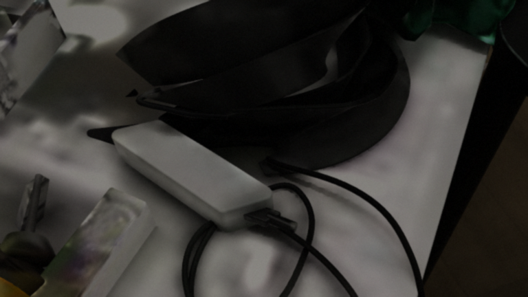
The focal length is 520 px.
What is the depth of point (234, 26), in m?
0.324
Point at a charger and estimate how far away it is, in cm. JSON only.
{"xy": [221, 179], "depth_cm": 32.6}
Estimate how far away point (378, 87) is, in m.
0.361
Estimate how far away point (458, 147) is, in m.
0.363
